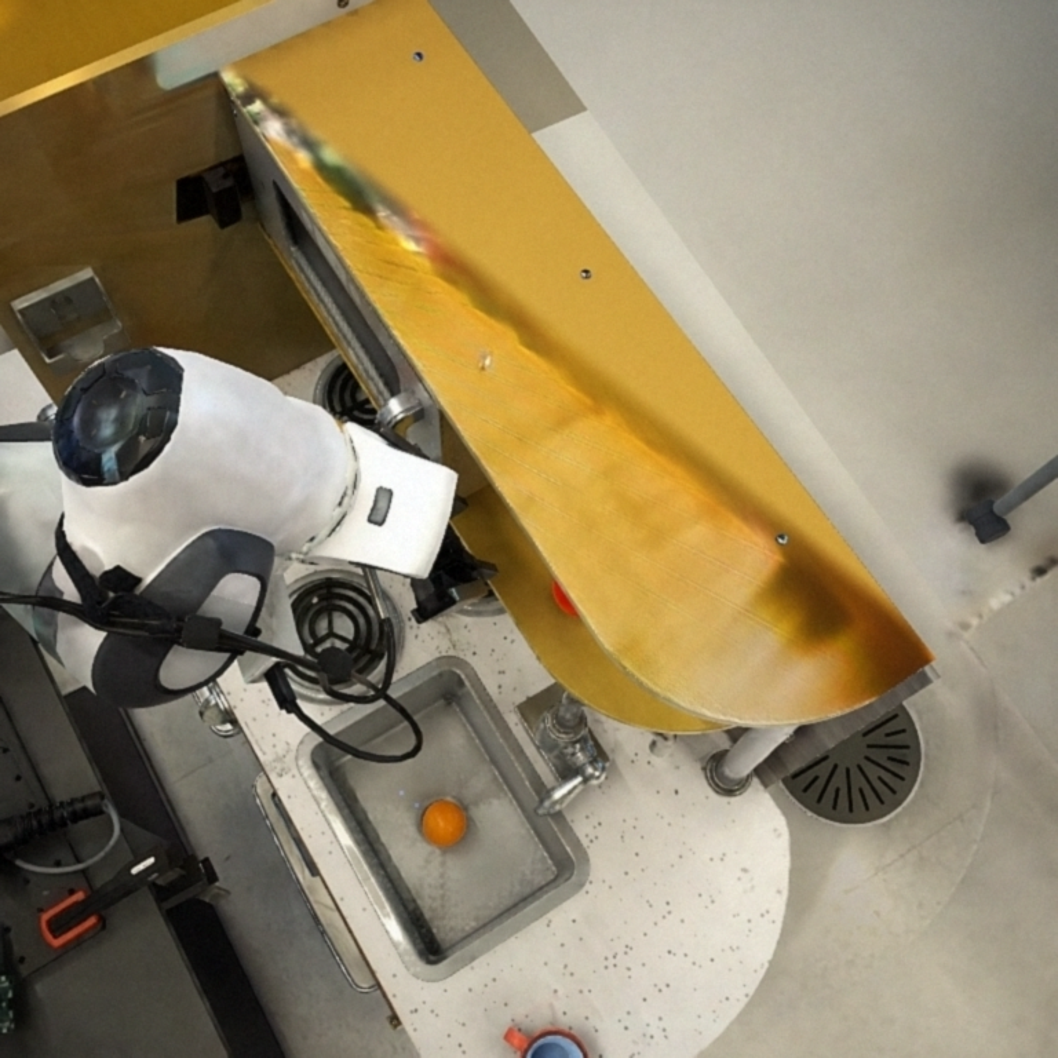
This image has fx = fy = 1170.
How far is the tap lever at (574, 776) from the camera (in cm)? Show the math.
Physical size ≈ 7.2 cm
Edge pixels: (536, 803), (601, 759)
Apparent size = √((601 − 536)² + (803 − 759)²) = 78 px
Distance from the camera = focal length × physical size ÷ apparent size = 1170 × 7.2 ÷ 78 = 108.0 cm
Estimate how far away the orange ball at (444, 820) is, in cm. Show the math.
Physical size ≈ 4.1 cm
Edge pixels: (444, 800), (444, 845)
Apparent size = 845 − 800 = 45 px
Distance from the camera = focal length × physical size ÷ apparent size = 1170 × 4.1 ÷ 45 = 106.6 cm
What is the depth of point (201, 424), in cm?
52.7
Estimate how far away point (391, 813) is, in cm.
112.9
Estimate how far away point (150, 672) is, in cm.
55.8
